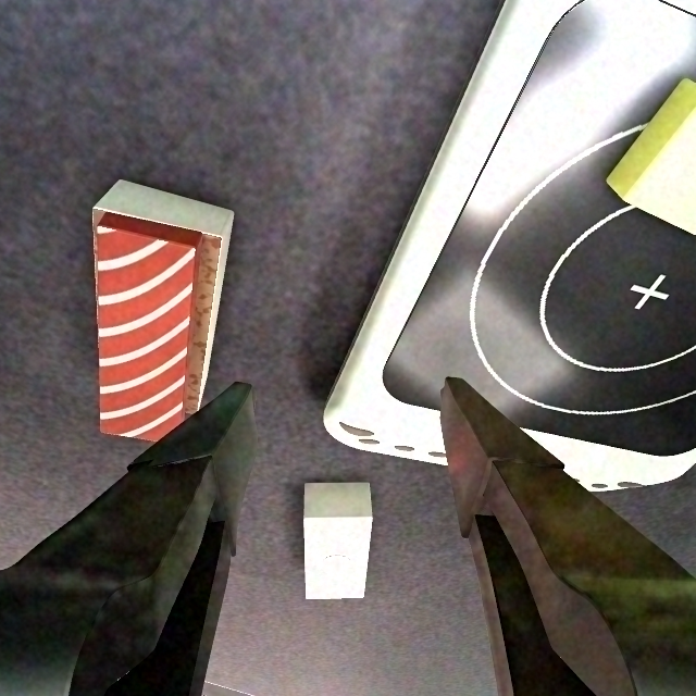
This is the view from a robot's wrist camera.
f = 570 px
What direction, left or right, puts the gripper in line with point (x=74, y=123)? left
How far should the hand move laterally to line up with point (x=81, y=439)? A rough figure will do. 11 cm to the left
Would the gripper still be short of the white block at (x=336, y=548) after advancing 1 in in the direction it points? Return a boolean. true
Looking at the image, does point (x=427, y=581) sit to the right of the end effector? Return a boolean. true
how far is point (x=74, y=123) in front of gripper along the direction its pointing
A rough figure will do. 6 cm
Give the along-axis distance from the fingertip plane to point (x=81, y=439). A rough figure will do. 7 cm
